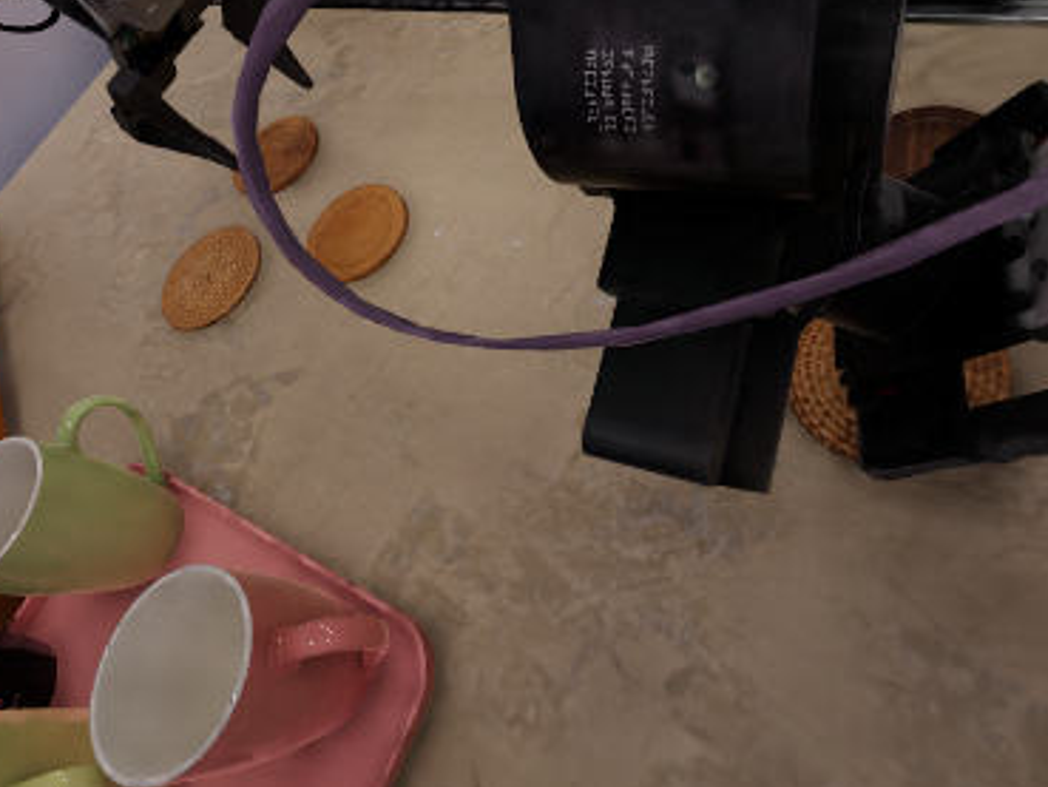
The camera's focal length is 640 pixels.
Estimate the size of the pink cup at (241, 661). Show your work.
True size: about 12.9 cm
Edge pixels: (91, 695), (388, 628)
Size in pixels = sqrt((388 - 91)^2 + (695 - 628)^2) = 304 px
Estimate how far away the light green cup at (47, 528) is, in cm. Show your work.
True size: about 9.7 cm
Edge pixels: (10, 437), (74, 593)
Size in pixels = sqrt((74 - 10)^2 + (593 - 437)^2) = 169 px
Distance from the camera = focal length * true size / size in pixels = 640 * 9.7 / 169 = 36.7 cm
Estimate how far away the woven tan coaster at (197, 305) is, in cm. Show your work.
True size: about 9.8 cm
Edge pixels: (167, 322), (254, 235)
Size in pixels = sqrt((254 - 167)^2 + (322 - 235)^2) = 123 px
Distance from the camera = focal length * true size / size in pixels = 640 * 9.8 / 123 = 51.0 cm
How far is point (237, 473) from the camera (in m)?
0.44
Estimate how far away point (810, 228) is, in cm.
20.1
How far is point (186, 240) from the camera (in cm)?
58.4
